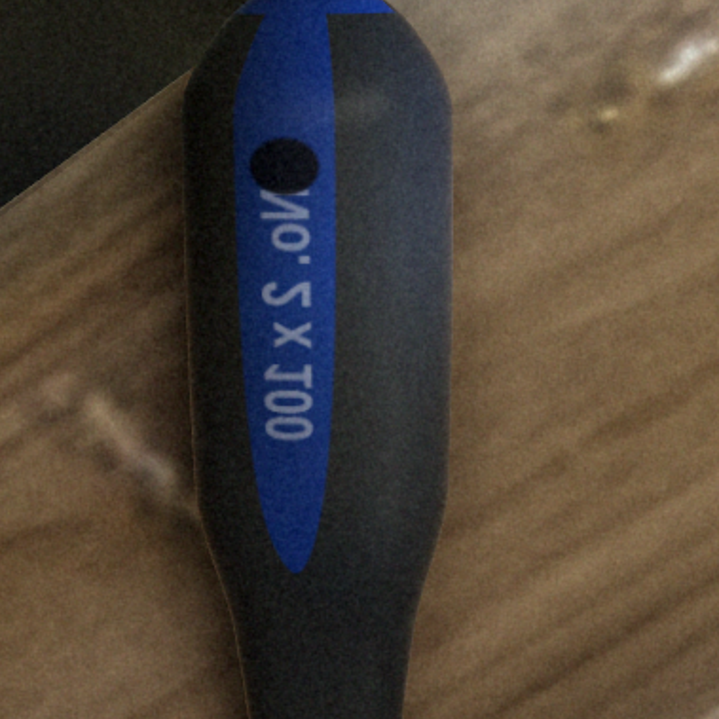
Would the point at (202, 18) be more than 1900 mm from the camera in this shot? no
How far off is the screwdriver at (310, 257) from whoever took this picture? 19.2 cm
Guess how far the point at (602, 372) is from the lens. 22.7 cm
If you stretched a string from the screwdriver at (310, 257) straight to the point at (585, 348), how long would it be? 5.0 cm
